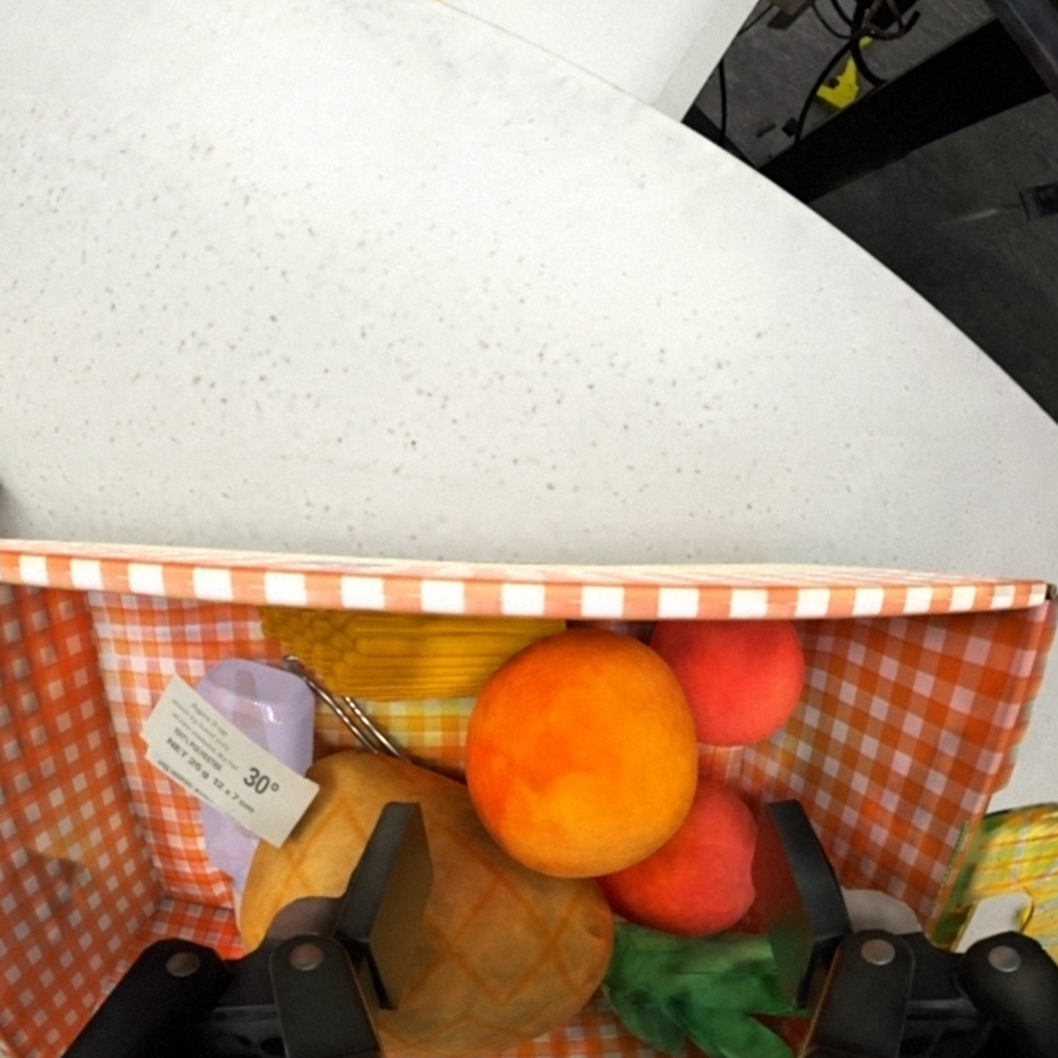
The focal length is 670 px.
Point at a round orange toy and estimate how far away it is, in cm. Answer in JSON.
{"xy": [550, 796], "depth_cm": 12.5}
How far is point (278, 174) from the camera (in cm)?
15.5
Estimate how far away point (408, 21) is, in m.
0.150
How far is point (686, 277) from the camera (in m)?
0.179
